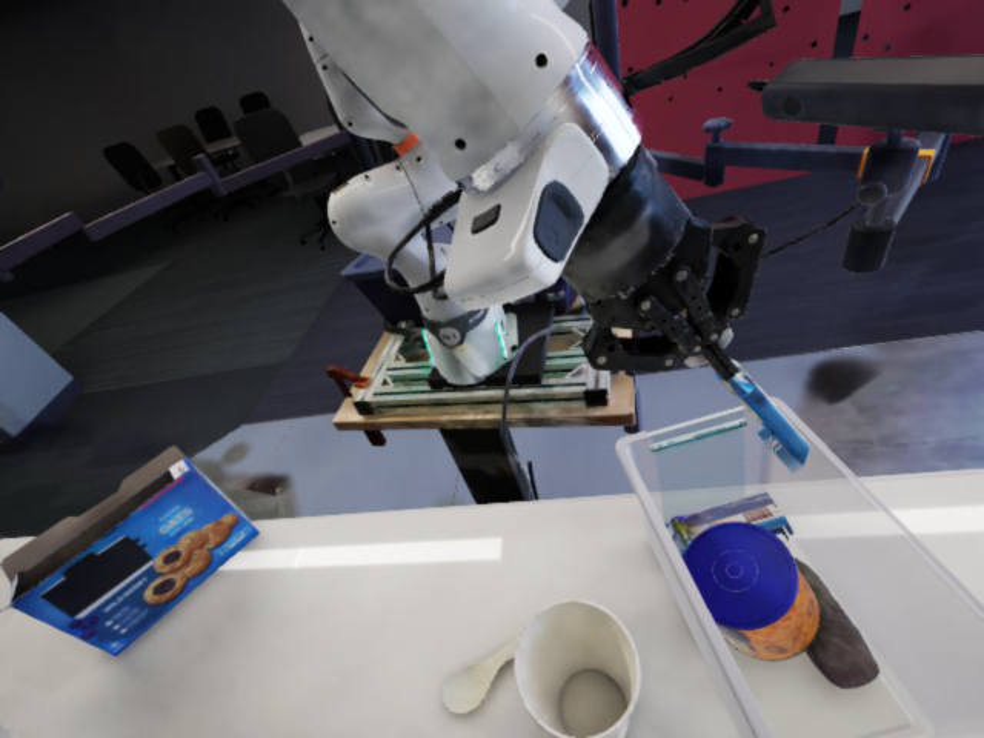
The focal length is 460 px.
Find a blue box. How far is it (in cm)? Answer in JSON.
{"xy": [166, 515], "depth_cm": 54.7}
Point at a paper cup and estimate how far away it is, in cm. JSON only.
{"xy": [563, 694], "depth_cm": 40.5}
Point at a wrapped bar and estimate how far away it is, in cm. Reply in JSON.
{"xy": [761, 406], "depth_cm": 33.6}
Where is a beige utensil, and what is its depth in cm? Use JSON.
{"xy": [465, 697], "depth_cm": 42.5}
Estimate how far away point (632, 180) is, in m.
0.217
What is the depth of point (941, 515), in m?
0.441
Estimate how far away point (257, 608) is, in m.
0.554
